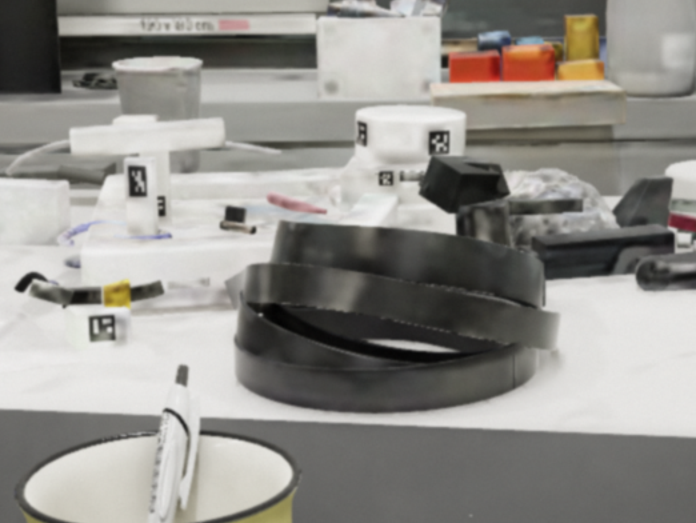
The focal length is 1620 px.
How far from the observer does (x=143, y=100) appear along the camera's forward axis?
1.63 metres

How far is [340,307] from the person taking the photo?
0.99 metres

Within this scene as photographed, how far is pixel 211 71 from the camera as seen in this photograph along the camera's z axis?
2.35 meters

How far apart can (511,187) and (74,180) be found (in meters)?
0.47

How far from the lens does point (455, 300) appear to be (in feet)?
3.24

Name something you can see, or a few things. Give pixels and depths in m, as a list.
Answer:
- black hoop (268, 275): 1.029 m
- pen (168, 458): 0.585 m

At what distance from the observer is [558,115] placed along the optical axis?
182.3 cm

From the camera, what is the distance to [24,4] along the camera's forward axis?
2.06 metres

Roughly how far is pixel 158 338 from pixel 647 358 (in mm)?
343

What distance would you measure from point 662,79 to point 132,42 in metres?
0.81

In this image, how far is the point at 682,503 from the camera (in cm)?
76.3

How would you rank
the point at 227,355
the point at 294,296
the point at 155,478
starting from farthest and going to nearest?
the point at 227,355
the point at 294,296
the point at 155,478

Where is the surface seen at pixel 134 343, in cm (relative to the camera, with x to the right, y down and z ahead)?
(-15.0, 5.7, 114.1)

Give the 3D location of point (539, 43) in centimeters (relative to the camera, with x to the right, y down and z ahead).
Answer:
(24.5, -27.9, 207.4)

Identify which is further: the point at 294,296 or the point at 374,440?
the point at 294,296

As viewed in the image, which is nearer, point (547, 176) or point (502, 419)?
point (502, 419)

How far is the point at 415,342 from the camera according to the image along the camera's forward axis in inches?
44.58

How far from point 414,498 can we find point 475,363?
0.719 ft
